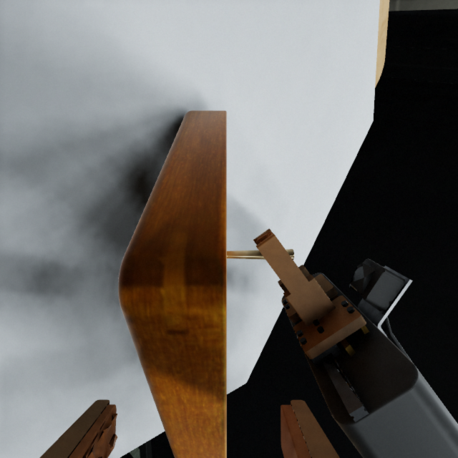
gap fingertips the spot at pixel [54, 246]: 87 mm
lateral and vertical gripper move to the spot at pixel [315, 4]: right by 72 mm; up by 228 mm
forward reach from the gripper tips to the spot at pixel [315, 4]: 112 mm
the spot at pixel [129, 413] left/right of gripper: left
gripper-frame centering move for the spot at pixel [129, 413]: left by 66 mm; down by 73 mm
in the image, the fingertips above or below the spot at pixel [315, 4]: below
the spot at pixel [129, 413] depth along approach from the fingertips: 130 mm
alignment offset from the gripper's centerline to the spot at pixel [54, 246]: left by 63 mm; up by 52 mm
